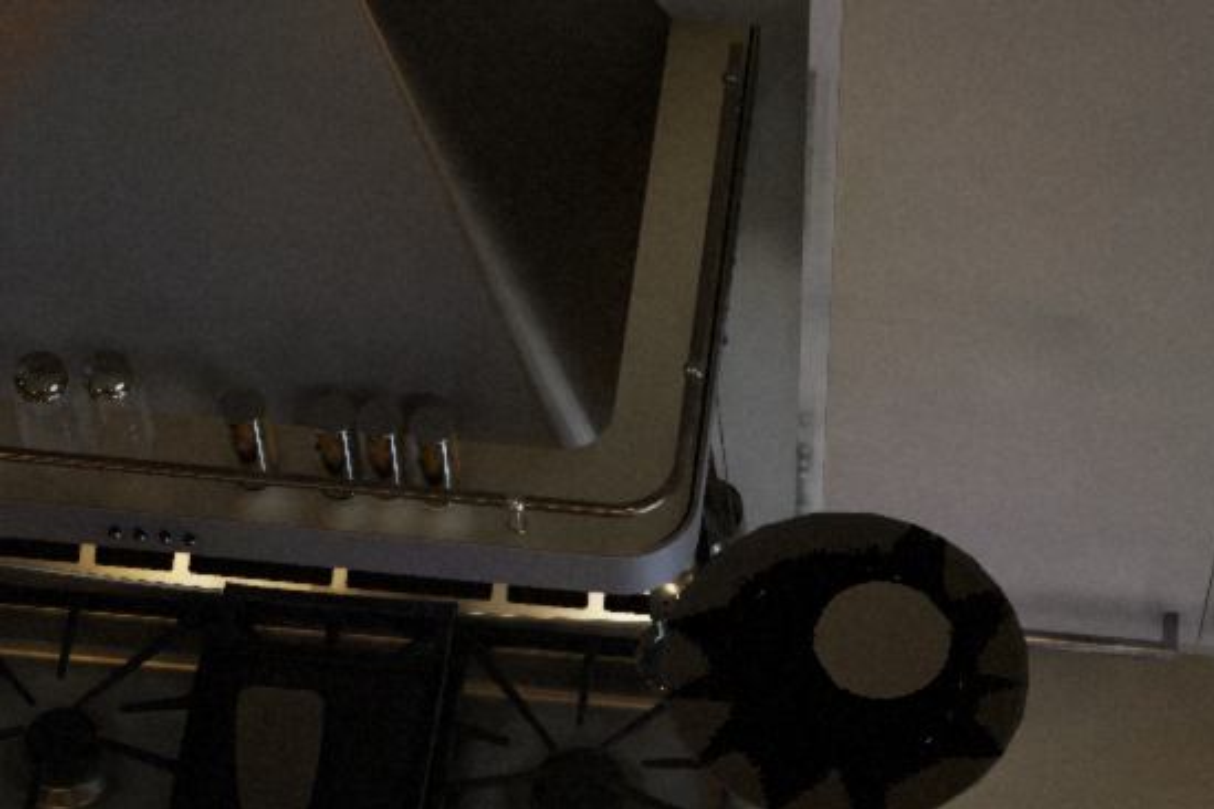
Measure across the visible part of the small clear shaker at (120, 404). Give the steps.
Real span ~ 4.5 cm
Edge pixels: (82, 413), (145, 399)
Span in pixels = sqrt((145 - 82)**2 + (413 - 399)**2) = 65 px
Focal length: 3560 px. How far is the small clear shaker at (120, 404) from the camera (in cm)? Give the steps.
Depth = focal length * real span / span in pixels = 3560 * 4.5 / 65 = 246.5 cm
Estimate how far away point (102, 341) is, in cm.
247.9
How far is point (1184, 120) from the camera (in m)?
2.23
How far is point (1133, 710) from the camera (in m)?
3.30
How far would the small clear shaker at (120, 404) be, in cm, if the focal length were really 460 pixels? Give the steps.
Depth = focal length * real span / span in pixels = 460 * 4.5 / 65 = 31.8 cm
